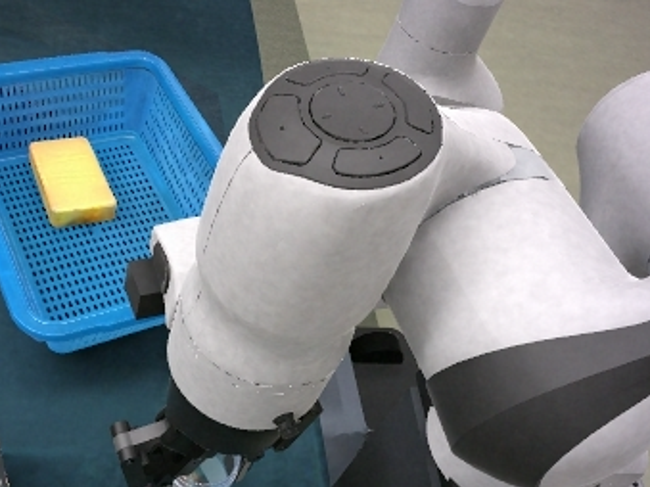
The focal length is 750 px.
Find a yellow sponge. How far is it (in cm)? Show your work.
Position in the image: (66, 165)
Endpoints: (40, 192), (101, 171)
Apparent span = sqrt((101 - 40)^2 + (192 - 171)^2) = 65 px
Physical span: about 7.1 cm
Distance from the camera = focal length * physical span / apparent span = 750 * 7.1 / 65 = 81.9 cm
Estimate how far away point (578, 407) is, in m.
0.272
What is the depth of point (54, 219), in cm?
81.1
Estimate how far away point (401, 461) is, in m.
0.801
